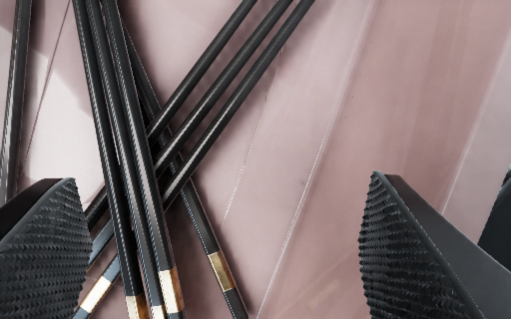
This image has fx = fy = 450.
Q1. In the photo, does the black chopstick near (212, 252) appear to the left of the hand?
(a) No (b) Yes
A1. b

Q2. The spot at (443, 155) sideways from the fingers: how far?
(a) left 0.06 m (b) right 0.06 m
A2. b

Q3. The gripper tips — how far from the spot at (338, 97)?
(a) 0.07 m (b) 0.12 m
A3. b

Q4. how far is the spot at (479, 133) off the gripper centerline, left or right?
(a) right 0.07 m (b) left 0.07 m
A4. a

